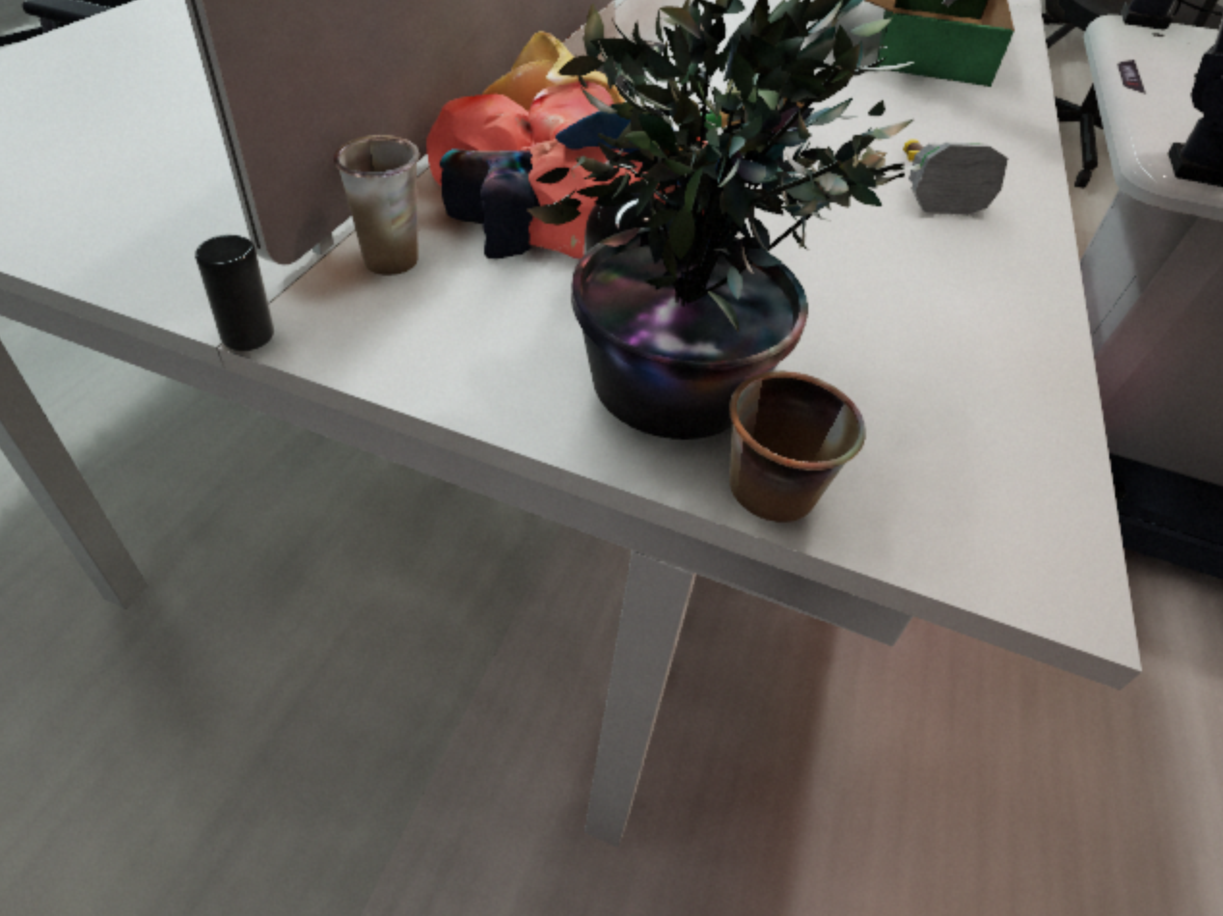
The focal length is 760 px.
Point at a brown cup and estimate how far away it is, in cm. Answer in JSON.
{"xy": [772, 471], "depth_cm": 48.7}
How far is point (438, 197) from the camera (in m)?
0.834
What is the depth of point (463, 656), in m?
1.225
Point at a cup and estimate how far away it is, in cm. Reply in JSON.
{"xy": [394, 234], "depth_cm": 69.3}
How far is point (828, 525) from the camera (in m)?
0.528
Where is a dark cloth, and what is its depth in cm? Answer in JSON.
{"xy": [494, 199], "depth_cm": 70.5}
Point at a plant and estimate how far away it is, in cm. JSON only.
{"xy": [668, 326], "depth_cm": 55.3}
